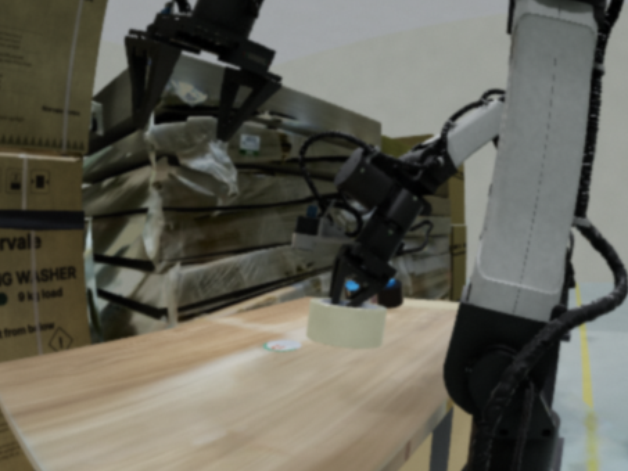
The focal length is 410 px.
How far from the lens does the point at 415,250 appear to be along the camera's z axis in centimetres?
57.0

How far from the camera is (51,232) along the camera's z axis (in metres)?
1.028

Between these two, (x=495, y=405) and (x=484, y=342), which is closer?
(x=495, y=405)

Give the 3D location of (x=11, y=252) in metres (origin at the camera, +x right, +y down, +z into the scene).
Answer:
(-0.843, 0.042, 0.915)

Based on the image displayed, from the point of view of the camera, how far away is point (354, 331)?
0.470 metres

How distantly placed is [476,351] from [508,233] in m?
0.069

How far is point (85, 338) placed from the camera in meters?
1.110

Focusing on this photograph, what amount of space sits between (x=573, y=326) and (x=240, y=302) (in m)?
1.282

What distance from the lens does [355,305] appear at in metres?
0.546

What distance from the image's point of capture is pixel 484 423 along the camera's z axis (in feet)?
0.522

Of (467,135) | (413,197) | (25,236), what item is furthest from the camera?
(25,236)

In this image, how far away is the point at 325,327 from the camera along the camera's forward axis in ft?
1.573

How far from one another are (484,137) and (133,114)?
0.524m

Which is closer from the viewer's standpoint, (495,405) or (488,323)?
(495,405)

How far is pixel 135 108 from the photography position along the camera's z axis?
30.9cm

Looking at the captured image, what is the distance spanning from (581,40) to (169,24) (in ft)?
0.976

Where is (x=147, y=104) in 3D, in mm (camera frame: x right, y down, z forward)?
(-134, -104, 295)

